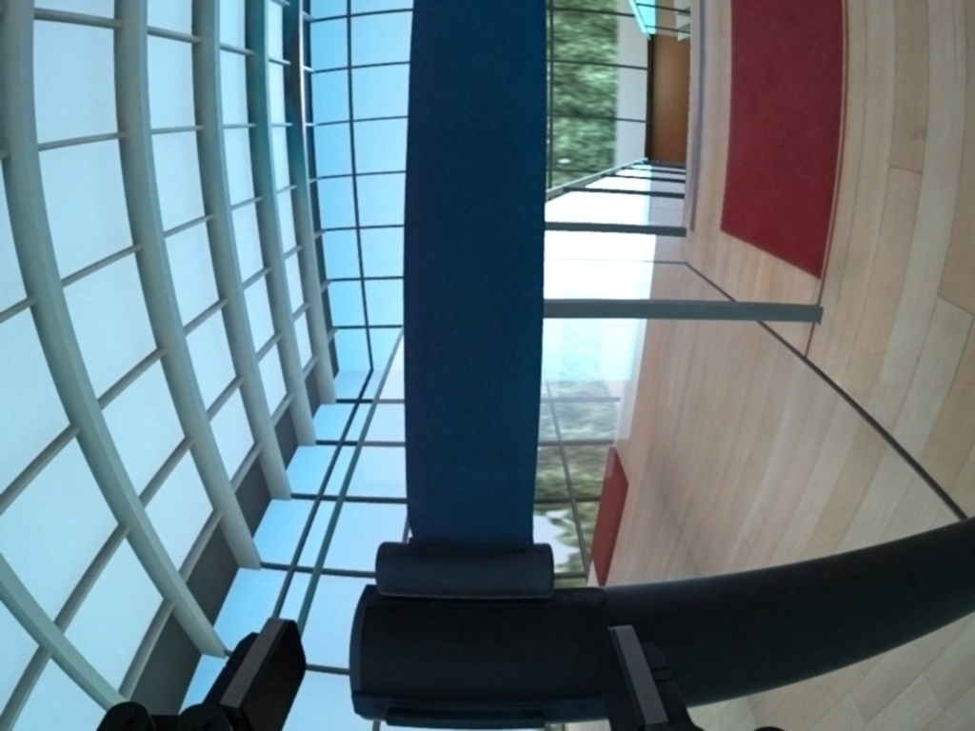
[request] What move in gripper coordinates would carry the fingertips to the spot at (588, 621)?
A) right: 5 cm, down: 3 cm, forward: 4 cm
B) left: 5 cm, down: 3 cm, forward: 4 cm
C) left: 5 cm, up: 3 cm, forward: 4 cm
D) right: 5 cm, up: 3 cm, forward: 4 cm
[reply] A) right: 5 cm, down: 3 cm, forward: 4 cm
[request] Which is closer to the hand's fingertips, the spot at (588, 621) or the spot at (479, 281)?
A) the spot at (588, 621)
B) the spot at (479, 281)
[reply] A) the spot at (588, 621)
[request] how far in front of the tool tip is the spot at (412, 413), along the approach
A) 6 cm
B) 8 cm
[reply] A) 6 cm
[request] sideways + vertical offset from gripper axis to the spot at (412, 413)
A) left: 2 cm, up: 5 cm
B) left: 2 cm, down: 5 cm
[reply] A) left: 2 cm, up: 5 cm
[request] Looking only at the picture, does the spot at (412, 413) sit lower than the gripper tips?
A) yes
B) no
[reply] B) no
